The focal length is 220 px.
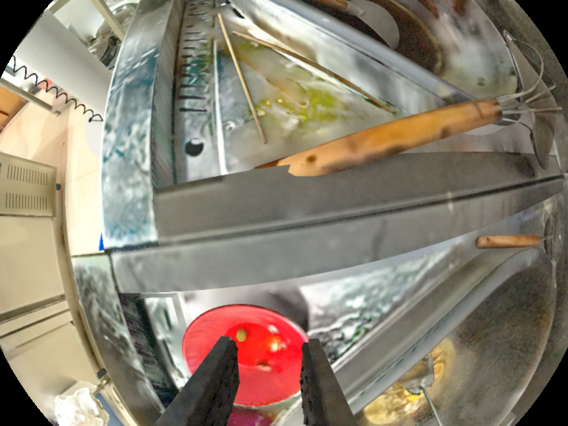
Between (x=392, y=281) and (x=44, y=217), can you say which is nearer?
(x=392, y=281)

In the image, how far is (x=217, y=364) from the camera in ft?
0.171

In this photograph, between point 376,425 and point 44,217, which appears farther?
point 44,217

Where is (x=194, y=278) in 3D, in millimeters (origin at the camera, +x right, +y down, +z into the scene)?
(-84, 62, 185)

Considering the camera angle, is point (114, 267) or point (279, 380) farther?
point (279, 380)

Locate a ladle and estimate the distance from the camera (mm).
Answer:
(371,11), 316 mm

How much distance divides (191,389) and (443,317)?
0.883ft

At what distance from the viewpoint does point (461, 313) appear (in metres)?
0.184

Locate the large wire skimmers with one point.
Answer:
(438, 121)

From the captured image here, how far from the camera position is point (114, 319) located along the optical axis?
17.6 centimetres

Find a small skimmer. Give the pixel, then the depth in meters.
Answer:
(485,242), 0.229 meters

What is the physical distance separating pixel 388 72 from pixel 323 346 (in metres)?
0.346

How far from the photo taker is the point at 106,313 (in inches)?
6.93

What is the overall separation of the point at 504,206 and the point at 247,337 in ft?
1.360

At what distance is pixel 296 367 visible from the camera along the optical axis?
8.24 inches

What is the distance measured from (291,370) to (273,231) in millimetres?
174

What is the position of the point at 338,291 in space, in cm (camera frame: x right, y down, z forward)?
(6.4, 9.2, 23.7)

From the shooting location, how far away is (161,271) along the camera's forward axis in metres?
0.184

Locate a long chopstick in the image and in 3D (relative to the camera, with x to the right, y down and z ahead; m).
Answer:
(252, 38), at (-0.045, -0.251, 0.239)

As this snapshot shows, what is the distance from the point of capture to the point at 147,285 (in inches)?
7.18

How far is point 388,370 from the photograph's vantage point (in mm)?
179
